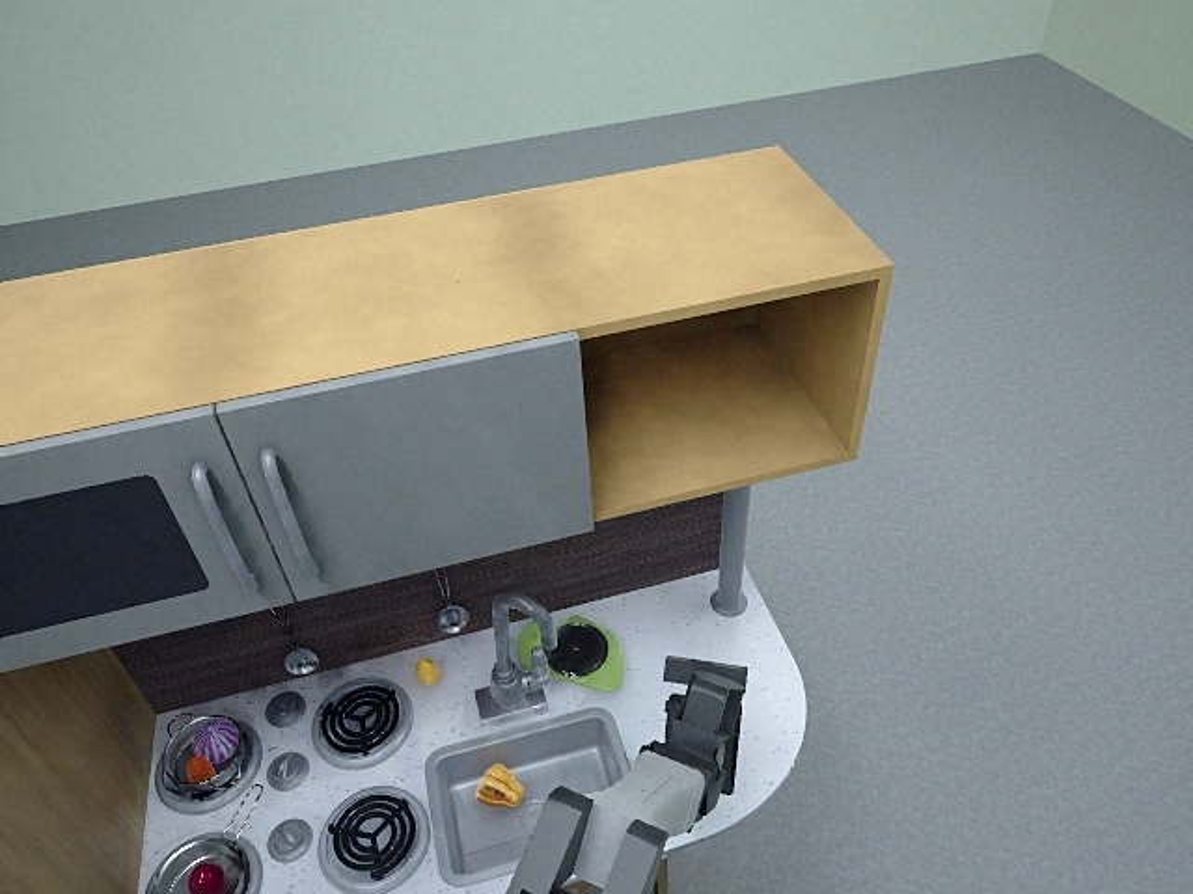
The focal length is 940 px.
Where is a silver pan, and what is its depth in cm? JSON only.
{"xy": [174, 880], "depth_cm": 109.0}
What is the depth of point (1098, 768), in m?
1.732
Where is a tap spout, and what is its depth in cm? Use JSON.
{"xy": [547, 636], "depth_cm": 111.3}
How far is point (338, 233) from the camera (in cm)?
89.0
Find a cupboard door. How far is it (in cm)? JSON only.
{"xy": [330, 500], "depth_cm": 79.0}
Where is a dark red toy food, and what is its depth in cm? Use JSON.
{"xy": [215, 878], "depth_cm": 105.9}
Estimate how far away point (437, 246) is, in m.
0.863
